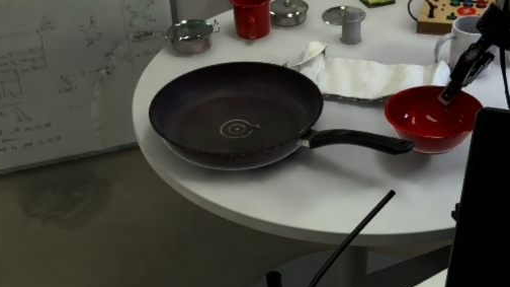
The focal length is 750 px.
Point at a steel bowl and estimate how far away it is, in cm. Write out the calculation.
Position in the image: (181, 41)
Endpoints: (163, 37), (212, 37)
Size in pixels = 212 - 163 = 49 px
Actual size ≈ 10.8 cm
Depth = focal length × actual size / size in pixels = 750 × 10.8 / 49 = 165.3 cm
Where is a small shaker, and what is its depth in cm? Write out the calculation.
Position in the image: (354, 25)
Endpoints: (351, 7), (351, 44)
Size in pixels = 44 - 7 = 37 px
Actual size ≈ 7.6 cm
Depth = focal length × actual size / size in pixels = 750 × 7.6 / 37 = 154.1 cm
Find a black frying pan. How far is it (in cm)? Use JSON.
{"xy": [275, 104], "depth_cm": 143.3}
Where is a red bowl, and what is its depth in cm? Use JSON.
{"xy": [450, 120], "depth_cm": 128.6}
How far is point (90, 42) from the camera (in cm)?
240.2
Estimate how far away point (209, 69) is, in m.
1.45
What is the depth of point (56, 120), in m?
2.52
